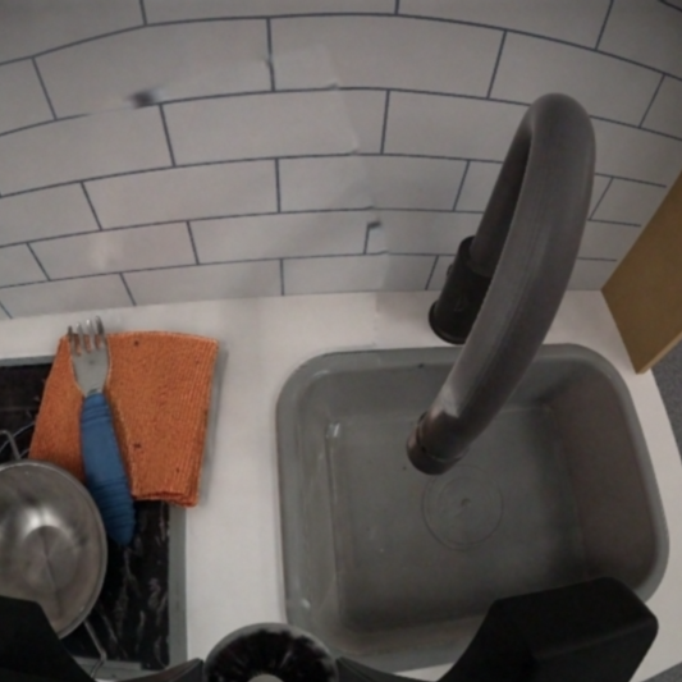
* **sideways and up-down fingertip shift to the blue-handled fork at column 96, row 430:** 9 cm left, 4 cm up
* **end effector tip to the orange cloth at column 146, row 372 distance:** 18 cm
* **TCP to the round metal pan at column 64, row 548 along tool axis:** 9 cm
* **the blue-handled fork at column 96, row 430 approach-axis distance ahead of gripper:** 12 cm
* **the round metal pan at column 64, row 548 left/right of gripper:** left
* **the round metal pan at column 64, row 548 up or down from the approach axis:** down
